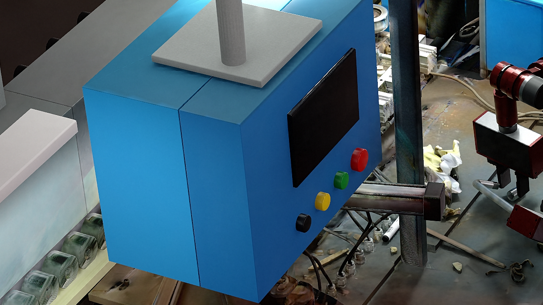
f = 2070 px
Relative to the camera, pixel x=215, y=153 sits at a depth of 3.15 m.
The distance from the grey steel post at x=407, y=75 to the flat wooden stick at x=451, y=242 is 0.44 m.
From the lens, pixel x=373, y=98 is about 3.50 m away.
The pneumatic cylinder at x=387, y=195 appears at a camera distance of 3.76 m.
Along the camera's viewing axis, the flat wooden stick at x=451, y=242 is 4.09 m out.
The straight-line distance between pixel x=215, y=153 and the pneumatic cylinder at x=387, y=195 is 0.69 m.
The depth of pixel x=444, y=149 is 4.37 m.
